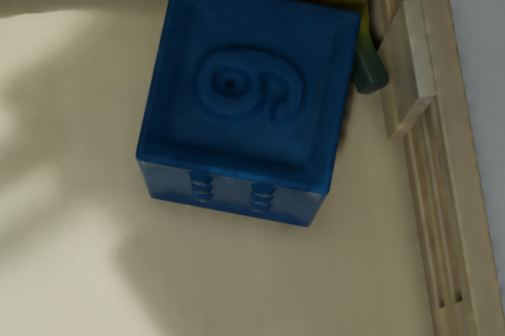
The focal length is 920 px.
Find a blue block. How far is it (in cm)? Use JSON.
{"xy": [241, 95], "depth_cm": 25.7}
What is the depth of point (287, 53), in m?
0.26
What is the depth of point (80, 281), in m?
0.30
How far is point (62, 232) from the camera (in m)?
0.30
